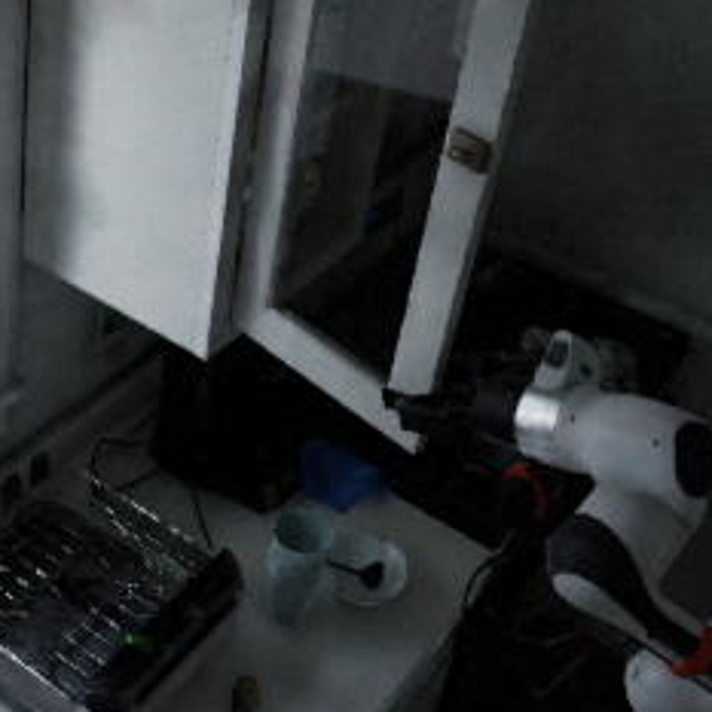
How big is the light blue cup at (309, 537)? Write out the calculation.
Actual size ≈ 8.7 cm
Opposite edges: (272, 537), (333, 537)
Apparent size = 333 - 272 = 61 px
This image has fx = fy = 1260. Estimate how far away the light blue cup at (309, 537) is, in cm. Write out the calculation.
Depth = focal length × actual size / apparent size = 1260 × 8.7 / 61 = 179.7 cm
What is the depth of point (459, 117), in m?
1.236
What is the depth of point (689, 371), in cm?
260.6
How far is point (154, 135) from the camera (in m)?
1.511
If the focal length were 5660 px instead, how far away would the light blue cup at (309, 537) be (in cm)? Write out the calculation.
Depth = focal length × actual size / apparent size = 5660 × 8.7 / 61 = 807.2 cm
